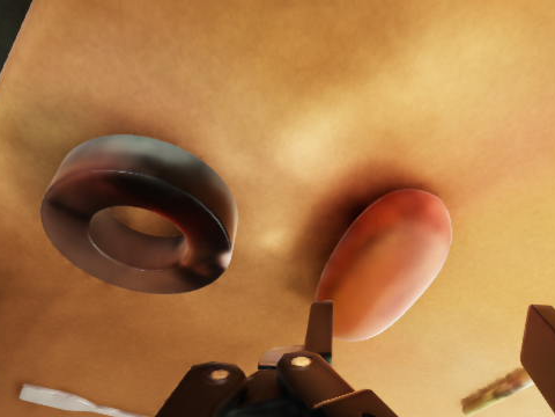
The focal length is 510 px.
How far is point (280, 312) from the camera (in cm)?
25.2
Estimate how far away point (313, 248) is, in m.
0.21
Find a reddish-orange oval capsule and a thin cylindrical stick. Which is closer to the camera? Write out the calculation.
Reddish-orange oval capsule: pixel (405, 243), depth ≈ 18.0 cm
Thin cylindrical stick: pixel (483, 401), depth ≈ 31.4 cm
Depths: 18.0 < 31.4
Closer: reddish-orange oval capsule
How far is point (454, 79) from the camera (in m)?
0.15
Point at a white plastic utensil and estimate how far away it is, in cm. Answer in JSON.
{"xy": [37, 394], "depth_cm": 32.5}
